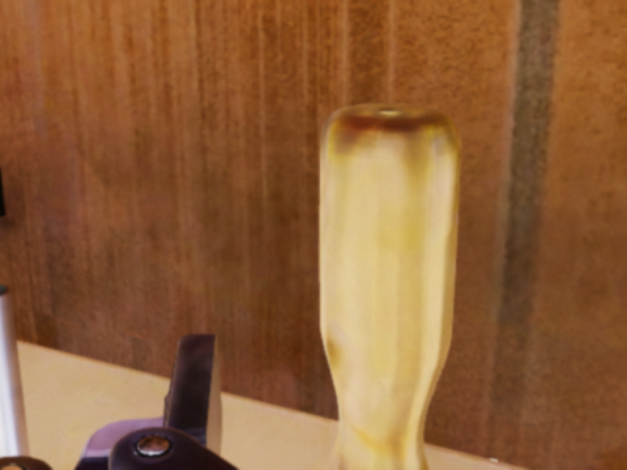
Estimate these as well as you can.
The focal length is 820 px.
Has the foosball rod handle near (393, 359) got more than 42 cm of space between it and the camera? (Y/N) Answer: N.
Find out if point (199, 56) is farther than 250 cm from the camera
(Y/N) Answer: N.
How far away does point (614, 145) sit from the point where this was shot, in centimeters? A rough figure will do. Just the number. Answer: 96
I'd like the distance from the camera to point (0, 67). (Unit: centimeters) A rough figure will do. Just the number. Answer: 133
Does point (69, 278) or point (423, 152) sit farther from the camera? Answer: point (69, 278)
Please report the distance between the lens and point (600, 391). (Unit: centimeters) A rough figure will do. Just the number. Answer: 105
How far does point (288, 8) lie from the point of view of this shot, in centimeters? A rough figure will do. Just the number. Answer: 108
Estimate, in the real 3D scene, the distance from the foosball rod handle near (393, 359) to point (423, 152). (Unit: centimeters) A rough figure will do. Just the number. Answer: 5
